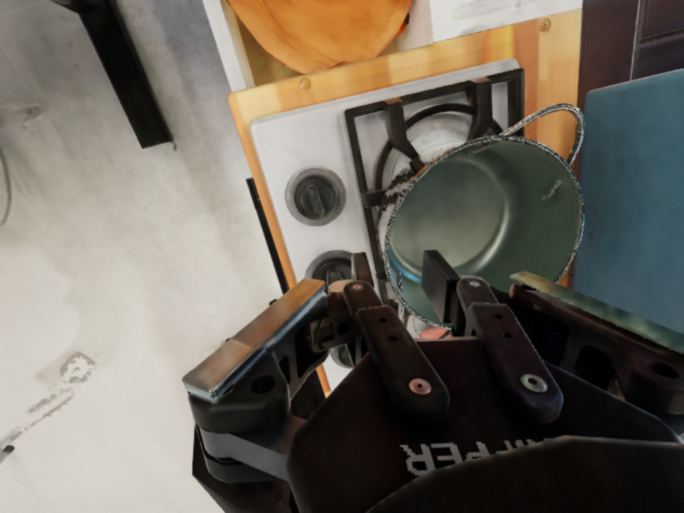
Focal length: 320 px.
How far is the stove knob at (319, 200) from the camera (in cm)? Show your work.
Real size: about 3.6 cm
Endpoints: (299, 180), (331, 212)
Size in the image = sqrt((331 - 299)^2 + (212 - 180)^2) = 45 px
Distance = focal length * real size / size in the image = 320 * 3.6 / 45 = 25.6 cm
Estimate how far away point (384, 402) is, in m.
0.075
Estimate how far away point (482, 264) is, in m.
0.276
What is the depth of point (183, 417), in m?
1.100
